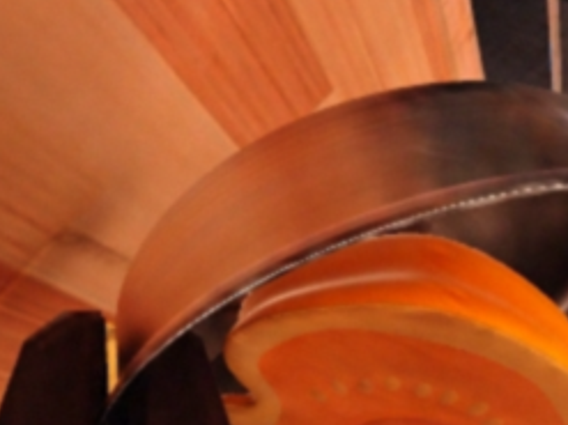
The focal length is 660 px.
Q1. Is it more than 1 in from the camera to pixel (261,233)? Write 1 for yes and 0 for no.
A1. 1

Q2. Checking: how far is the orange pumpkin at (458,416) from pixel (348,235)? Reply in plain English.
A2. Best guess: 1.4 in.

Q3. dist pixel (261,233) to pixel (380,138)? Reply in plain English.
A3. About 0.7 in, straight-line.

Q4. Find the depth of the orange pumpkin at (458,416). Reply in plain English.
A4. About 3.4 in from the camera.

Q5. Where along the depth axis is pixel (401,382), counting from the camera? Reply in plain English.
A5. Depth: 3.3 in.

Q6. Range to pixel (203,283)? Reply in plain English.
A6. Somewhere near 3.0 in.

Q7. is pixel (261,405) closer than 2 in to the camera
Write 1 for yes and 0 for no.
A7. 0

